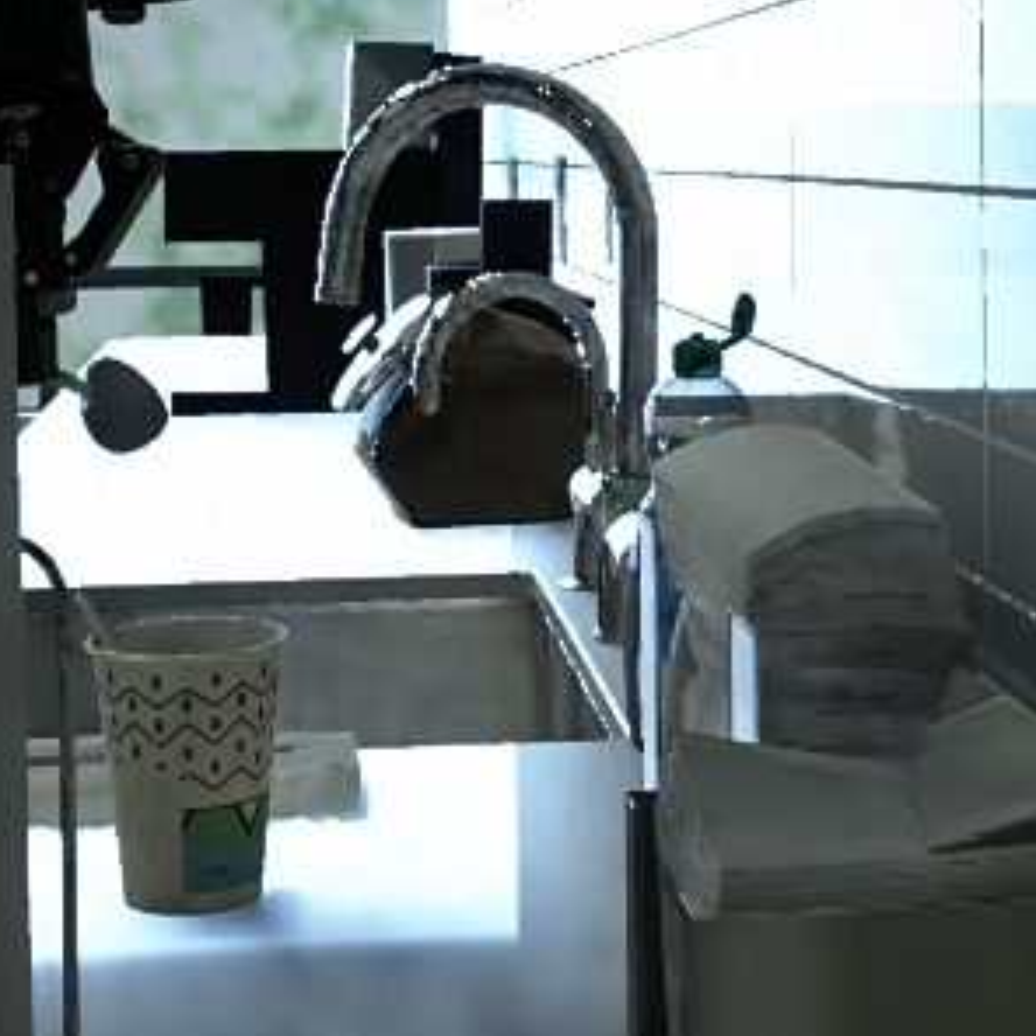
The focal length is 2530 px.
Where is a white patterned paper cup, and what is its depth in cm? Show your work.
Pixel: (194, 841)
Edge pixels: (187, 616), (187, 917)
Size in pixels = 917 − 616 = 301 px
Real size ≈ 13.6 cm
Distance = focal length × real size ÷ size in pixels = 2530 × 13.6 ÷ 301 = 114.3 cm
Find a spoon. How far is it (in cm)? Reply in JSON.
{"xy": [110, 386], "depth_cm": 116.4}
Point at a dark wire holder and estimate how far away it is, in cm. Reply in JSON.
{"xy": [75, 1023], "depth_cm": 77.4}
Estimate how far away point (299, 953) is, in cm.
103.1
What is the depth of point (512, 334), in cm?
216.3
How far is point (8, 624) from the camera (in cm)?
71.9
